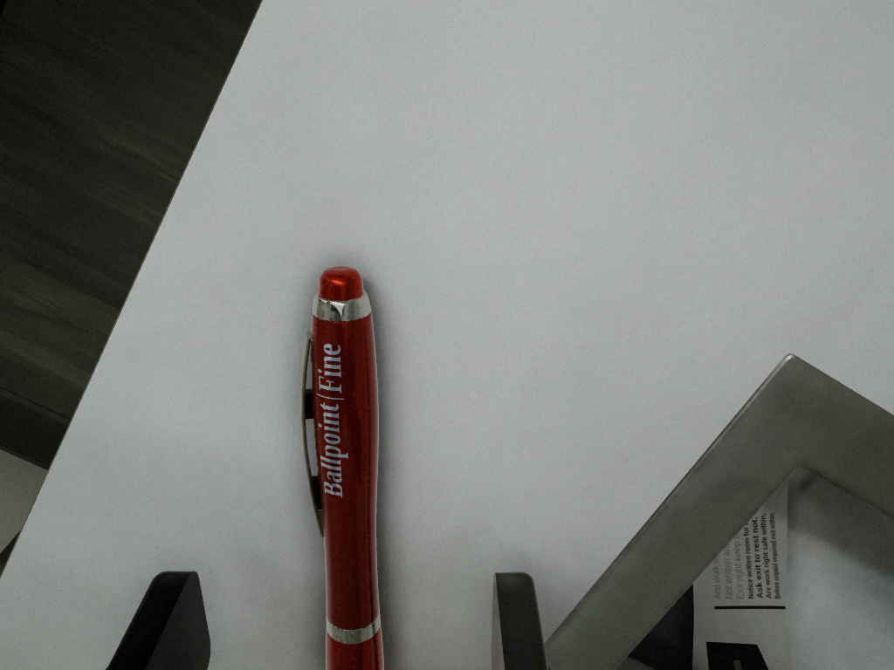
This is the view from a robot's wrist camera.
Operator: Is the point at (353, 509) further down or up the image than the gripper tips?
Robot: up
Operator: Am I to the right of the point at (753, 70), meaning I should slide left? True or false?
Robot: false
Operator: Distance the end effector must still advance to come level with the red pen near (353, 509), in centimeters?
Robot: about 1.4 cm
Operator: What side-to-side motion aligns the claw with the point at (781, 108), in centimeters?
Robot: right 7.7 cm
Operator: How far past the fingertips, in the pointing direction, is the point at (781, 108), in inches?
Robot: about 1.1 in
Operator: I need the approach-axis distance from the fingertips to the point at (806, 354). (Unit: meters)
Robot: about 0.027 m
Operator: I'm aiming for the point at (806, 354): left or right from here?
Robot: right
